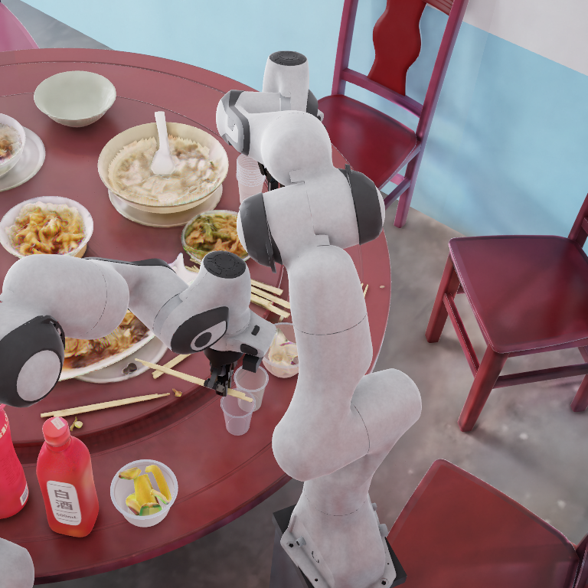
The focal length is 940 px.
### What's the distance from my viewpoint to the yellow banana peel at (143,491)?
~1.71 meters

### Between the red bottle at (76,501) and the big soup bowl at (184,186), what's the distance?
~0.89 meters

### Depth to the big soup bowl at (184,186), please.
~2.23 meters

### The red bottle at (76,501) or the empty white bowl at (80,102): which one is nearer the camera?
The red bottle

